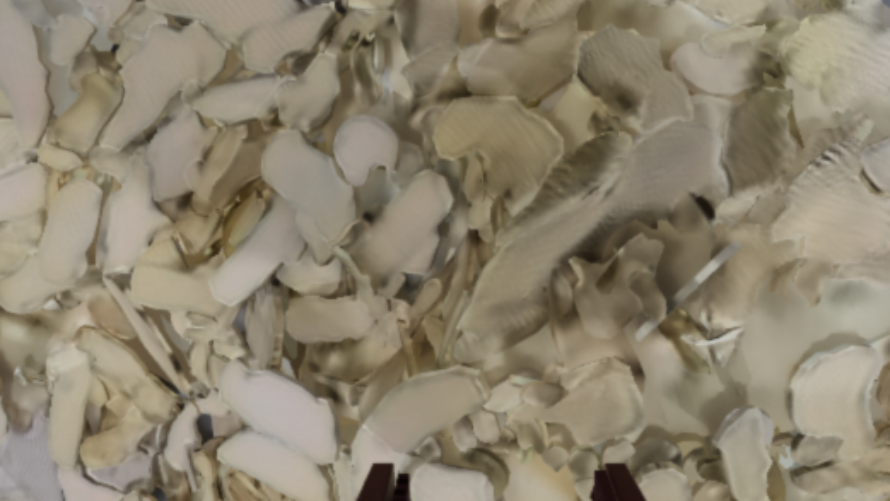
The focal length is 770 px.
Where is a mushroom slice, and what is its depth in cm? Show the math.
Position in the image: (639, 279)
Opposite edges: (574, 302), (653, 276)
Apparent size = sqrt((653 - 574)^2 + (302 - 276)^2) = 83 px
True size: about 2.3 cm
Distance = focal length * true size / apparent size = 770 * 2.3 / 83 = 21.3 cm
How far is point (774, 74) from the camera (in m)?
0.258
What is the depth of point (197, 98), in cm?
27.0
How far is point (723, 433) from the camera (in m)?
0.206
